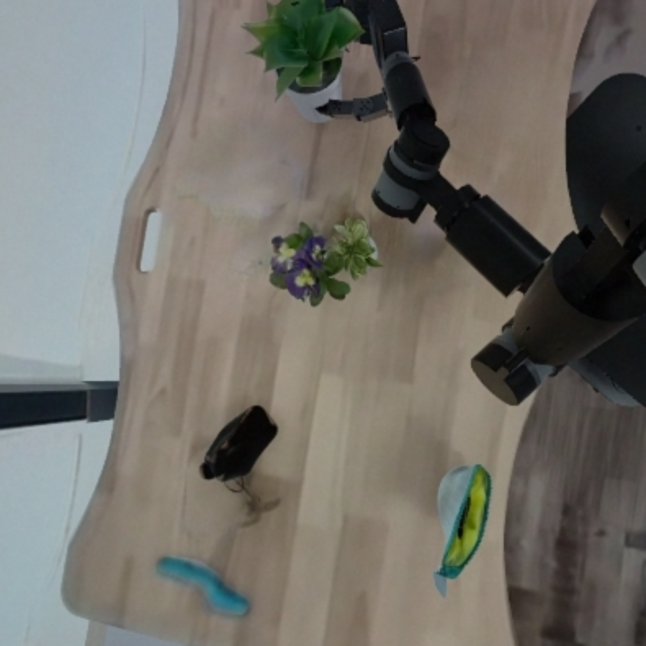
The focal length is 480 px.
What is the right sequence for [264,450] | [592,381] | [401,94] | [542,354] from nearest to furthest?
[542,354] → [401,94] → [264,450] → [592,381]

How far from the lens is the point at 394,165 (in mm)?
610

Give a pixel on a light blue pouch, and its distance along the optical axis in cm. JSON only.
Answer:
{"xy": [480, 489], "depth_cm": 61.2}

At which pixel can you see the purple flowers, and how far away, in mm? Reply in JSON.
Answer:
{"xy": [308, 273], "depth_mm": 714}

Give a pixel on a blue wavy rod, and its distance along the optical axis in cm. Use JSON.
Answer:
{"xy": [229, 601], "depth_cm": 80.5}

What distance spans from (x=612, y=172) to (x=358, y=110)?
2.303 ft

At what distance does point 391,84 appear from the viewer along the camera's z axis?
0.648 meters

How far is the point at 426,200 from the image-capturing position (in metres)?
0.611

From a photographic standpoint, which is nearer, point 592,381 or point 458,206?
point 458,206

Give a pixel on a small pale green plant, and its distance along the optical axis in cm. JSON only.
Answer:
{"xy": [354, 239], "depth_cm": 77.6}

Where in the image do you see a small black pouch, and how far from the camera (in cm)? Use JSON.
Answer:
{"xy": [241, 434], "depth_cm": 75.6}

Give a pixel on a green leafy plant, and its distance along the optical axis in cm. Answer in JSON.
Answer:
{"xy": [308, 59], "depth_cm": 76.3}

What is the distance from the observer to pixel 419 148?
0.578m

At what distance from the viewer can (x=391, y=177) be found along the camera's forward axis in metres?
0.617

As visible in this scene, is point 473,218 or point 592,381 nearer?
point 473,218

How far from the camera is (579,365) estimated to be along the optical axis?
48.81 inches

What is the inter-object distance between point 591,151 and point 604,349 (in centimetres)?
46.0

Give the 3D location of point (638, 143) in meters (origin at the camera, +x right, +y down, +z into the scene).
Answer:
(0.723, -0.410, 1.114)

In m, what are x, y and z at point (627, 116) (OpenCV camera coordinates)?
(0.701, -0.472, 1.126)

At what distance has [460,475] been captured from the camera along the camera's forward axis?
66.3 cm

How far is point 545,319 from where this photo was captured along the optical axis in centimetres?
40.3

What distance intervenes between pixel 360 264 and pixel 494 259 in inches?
9.68

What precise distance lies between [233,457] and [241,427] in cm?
4.8
